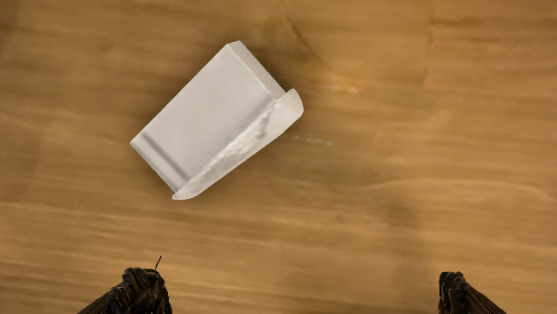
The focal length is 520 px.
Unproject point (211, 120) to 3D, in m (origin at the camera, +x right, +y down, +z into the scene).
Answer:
(-0.022, -0.012, 0.167)

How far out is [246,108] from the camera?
0.163 meters

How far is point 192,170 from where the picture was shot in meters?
0.174

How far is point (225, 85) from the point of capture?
16.3cm

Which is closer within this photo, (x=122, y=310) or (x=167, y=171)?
(x=122, y=310)

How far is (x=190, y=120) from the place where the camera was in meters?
0.169

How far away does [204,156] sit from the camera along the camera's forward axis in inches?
6.76

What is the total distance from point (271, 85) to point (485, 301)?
10.2 centimetres

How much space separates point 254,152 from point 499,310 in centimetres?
10.3

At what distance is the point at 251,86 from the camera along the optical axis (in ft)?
0.527

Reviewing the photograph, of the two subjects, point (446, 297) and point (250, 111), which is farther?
point (250, 111)

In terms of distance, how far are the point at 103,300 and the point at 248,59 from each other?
100 millimetres

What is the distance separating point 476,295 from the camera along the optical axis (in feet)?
0.277

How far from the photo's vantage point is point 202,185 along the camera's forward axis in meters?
0.175

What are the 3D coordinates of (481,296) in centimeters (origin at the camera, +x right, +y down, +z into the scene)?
(3.3, 2.3, 8.4)

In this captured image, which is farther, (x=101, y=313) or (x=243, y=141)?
(x=243, y=141)

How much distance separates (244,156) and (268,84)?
0.025m
